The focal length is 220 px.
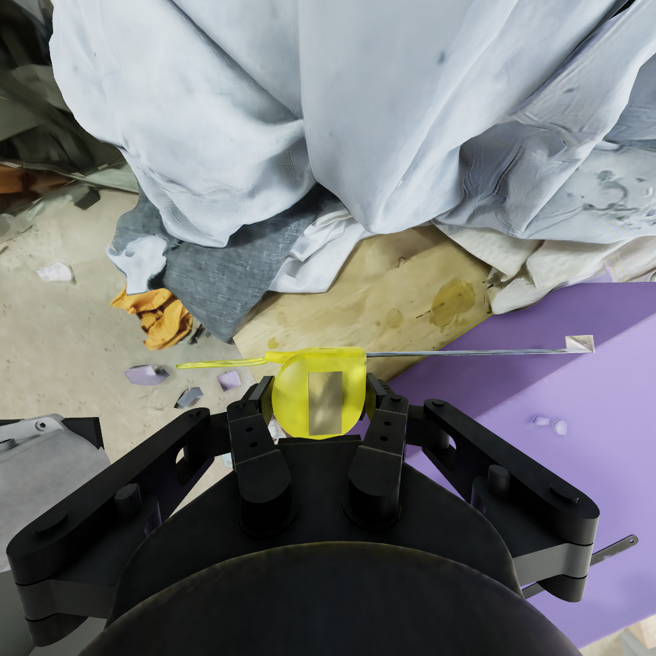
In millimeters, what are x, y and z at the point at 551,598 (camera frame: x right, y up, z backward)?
(250, -303, -244)

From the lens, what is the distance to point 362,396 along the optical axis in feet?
0.443

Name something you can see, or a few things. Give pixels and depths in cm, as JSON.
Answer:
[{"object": "yellow tape measure", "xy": [326, 376], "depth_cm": 12.8}, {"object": "thin metal blade", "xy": [623, 545], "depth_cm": 20.1}, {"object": "dark grey fabric", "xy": [221, 285], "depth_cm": 28.5}, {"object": "grey-green cloth", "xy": [108, 176], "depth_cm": 89.7}, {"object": "small pale purple chunk", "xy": [135, 376], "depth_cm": 98.9}]

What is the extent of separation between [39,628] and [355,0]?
0.742 feet

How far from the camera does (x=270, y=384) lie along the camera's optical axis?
13.5 cm

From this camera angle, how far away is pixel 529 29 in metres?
0.097

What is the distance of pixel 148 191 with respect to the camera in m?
0.248

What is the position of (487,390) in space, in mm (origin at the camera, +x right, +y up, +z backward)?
(166, -65, -227)

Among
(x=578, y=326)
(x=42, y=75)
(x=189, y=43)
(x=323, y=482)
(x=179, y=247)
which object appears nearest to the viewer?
(x=323, y=482)

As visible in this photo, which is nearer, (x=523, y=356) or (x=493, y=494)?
(x=493, y=494)

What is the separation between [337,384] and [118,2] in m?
0.247

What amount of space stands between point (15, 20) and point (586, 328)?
1876 mm

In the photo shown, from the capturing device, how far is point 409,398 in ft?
0.945

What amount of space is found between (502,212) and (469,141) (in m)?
0.080

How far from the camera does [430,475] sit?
0.216 metres

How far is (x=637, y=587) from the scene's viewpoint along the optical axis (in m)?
0.244

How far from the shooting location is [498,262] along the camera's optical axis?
28.3cm

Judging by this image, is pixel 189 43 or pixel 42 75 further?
pixel 42 75
